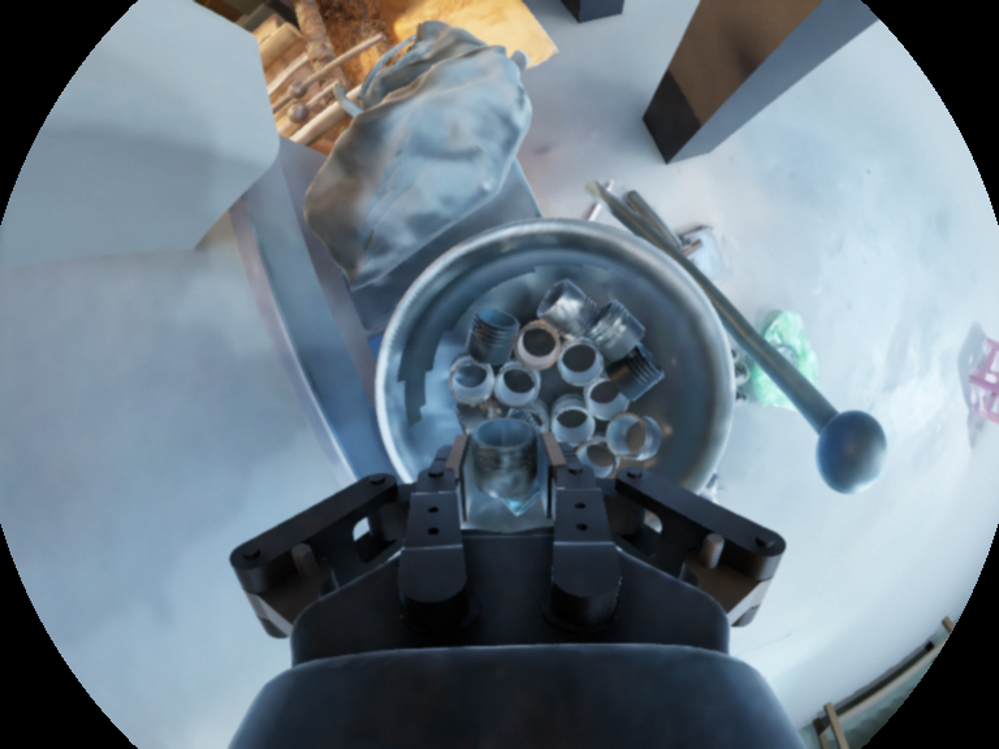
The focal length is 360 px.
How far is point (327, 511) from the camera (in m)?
0.085
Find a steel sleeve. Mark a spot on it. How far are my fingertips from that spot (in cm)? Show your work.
Where the fingertips would meet: pixel (505, 460), depth ≈ 15.0 cm
Steel sleeve: pixel (514, 471), depth ≈ 14.2 cm
Forward = object depth - fingertip depth = 14.2 - 15.0 = -0.8 cm
Right of the fingertips ≈ 0.4 cm
Down from the fingertips ≈ 0.3 cm
Distance = √(forward² + right² + down²) = √((-0.8)² + 0.4² + 0.3²) = 0.9 cm
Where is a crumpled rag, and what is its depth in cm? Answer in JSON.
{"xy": [478, 116], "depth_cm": 14.4}
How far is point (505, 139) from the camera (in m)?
0.157
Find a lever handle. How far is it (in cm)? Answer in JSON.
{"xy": [846, 454], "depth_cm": 10.6}
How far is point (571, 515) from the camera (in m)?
0.076
